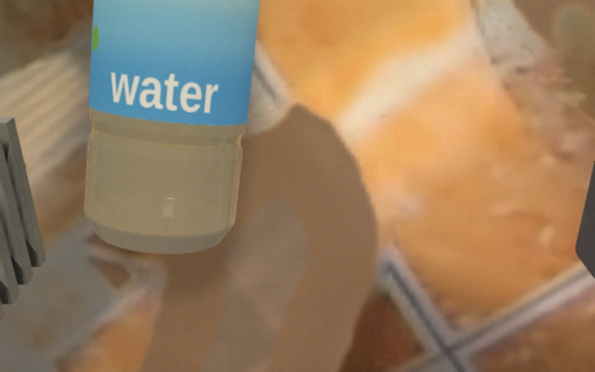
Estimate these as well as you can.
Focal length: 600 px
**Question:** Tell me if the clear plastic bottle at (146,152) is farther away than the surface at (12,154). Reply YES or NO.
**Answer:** YES

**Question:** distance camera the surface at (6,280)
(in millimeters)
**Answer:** About 70 mm

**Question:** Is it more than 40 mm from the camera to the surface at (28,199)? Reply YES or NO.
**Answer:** YES

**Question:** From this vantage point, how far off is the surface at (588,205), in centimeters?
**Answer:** About 7.5 cm

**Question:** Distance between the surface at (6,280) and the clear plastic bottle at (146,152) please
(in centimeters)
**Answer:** About 13.5 cm

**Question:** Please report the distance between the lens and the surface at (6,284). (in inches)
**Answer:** About 2.8 in

